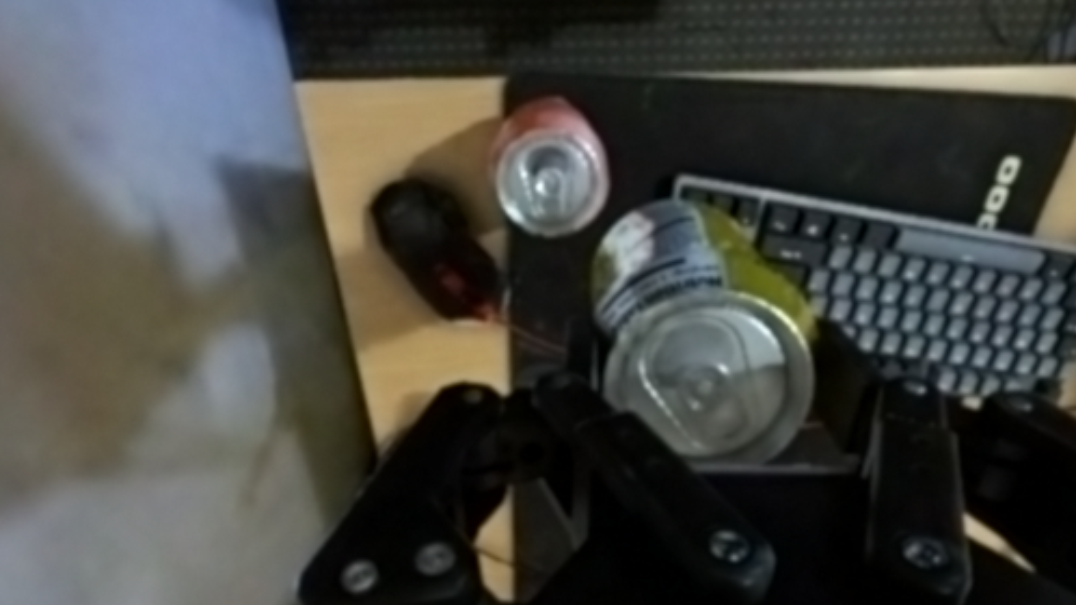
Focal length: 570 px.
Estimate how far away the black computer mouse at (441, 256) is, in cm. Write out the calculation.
Physical size ≈ 12.3 cm
Opposite edges: (391, 182), (487, 323)
Size in pixels = √((487 − 391)² + (323 − 182)²) = 171 px
Distance = focal length × physical size / size in pixels = 570 × 12.3 / 171 = 41.0 cm
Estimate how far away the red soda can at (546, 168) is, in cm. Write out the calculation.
Physical size ≈ 6.6 cm
Opposite edges: (503, 125), (594, 215)
Size in pixels = √((594 − 503)² + (215 − 125)²) = 128 px
Distance = focal length × physical size / size in pixels = 570 × 6.6 / 128 = 29.4 cm
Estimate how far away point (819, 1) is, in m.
1.021
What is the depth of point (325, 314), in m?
1.151
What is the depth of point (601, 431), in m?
0.098
